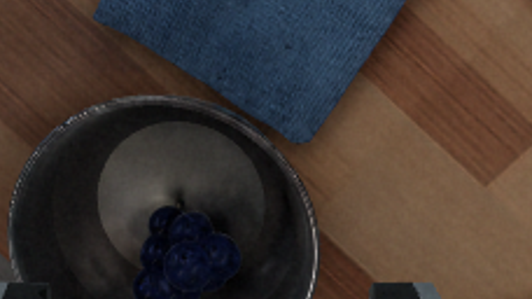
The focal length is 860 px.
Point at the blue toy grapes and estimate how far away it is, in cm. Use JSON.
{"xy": [169, 269], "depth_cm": 33.4}
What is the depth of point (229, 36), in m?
0.337
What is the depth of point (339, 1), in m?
0.328
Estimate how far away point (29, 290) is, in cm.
20.4
